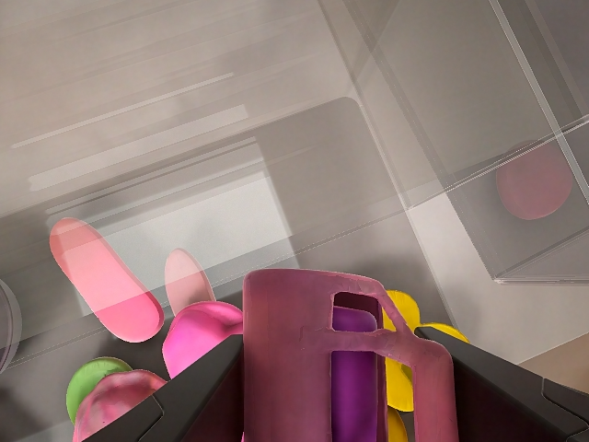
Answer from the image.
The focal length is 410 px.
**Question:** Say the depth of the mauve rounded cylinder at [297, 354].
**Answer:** 83 mm.

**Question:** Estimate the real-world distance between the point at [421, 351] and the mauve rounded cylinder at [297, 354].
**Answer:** 25 mm.

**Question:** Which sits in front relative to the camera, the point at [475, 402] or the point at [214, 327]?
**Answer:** The point at [475, 402].

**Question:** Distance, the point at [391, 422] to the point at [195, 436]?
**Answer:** 149 mm.

